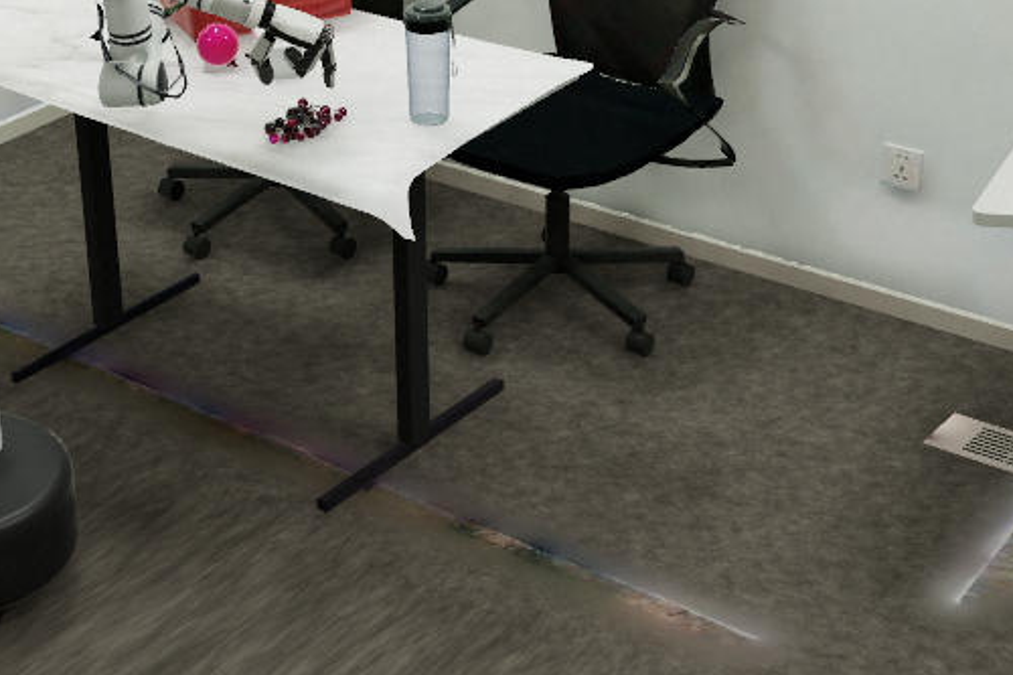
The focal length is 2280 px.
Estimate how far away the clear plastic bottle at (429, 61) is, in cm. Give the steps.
Physical size ~ 21.8 cm
Opposite edges: (426, 0), (434, 125)
Apparent size = sqrt((434 - 426)**2 + (125 - 0)**2) = 125 px
Distance = focal length * physical size / apparent size = 2280 * 21.8 / 125 = 397.6 cm
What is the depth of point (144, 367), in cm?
469.1
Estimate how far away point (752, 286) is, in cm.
490.5
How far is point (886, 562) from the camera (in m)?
3.955
